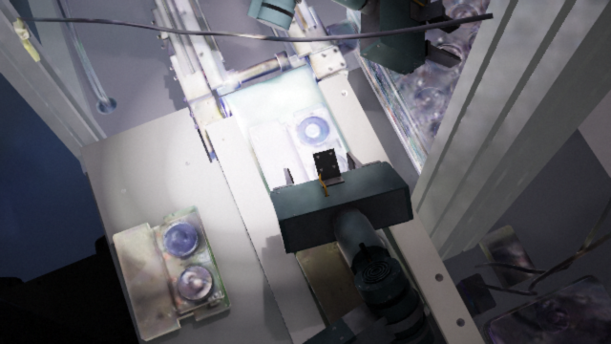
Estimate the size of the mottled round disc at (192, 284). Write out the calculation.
Physical size: about 4.5 cm
Opposite edges: (182, 295), (207, 270)
Size in pixels = sqrt((207 - 182)^2 + (295 - 270)^2) = 35 px
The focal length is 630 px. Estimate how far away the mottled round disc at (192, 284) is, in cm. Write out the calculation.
Distance = focal length * physical size / size in pixels = 630 * 4.5 / 35 = 81.0 cm
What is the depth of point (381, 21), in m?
0.847
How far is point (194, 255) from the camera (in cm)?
85.0
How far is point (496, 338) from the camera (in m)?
0.837
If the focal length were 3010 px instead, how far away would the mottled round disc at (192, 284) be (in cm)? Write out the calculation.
Distance = focal length * physical size / size in pixels = 3010 * 4.5 / 35 = 387.0 cm
